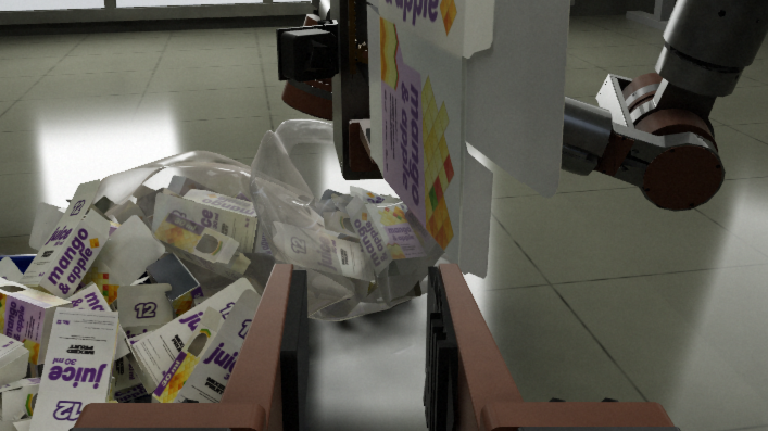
<question>On which side, left or right, of the fingers is the spot at <335, 3>?</question>
<answer>left</answer>
<question>How far forward is the spot at <335, 3>, measured from the fingertips along where the gripper points?</question>
<answer>~30.0 cm</answer>
<question>How much should the hand move up or down, in its own frame, to line up with the spot at <335, 3>?</question>
<answer>up: 3.4 cm</answer>
